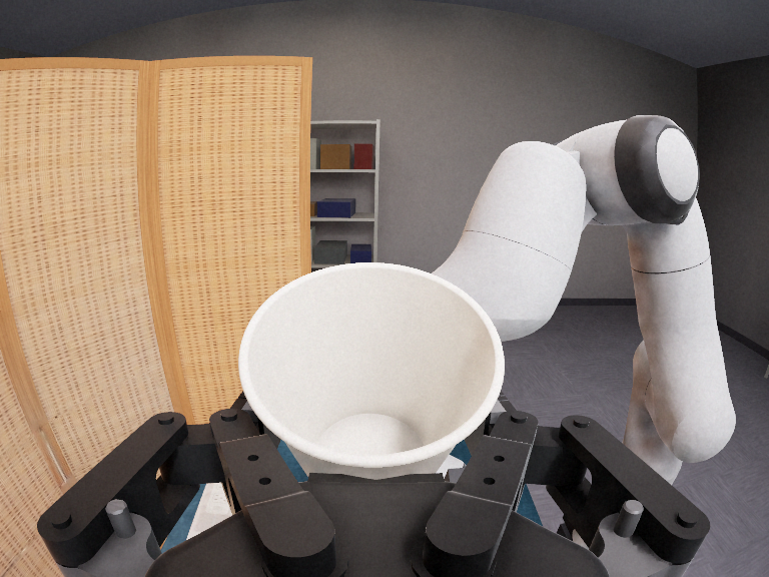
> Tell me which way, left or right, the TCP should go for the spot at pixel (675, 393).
right
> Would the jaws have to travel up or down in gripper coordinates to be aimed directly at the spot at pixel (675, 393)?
down
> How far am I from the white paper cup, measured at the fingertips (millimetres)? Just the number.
17
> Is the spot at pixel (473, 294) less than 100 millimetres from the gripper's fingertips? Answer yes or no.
no
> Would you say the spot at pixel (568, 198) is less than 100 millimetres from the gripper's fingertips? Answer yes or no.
no
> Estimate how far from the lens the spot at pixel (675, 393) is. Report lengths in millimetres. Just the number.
360
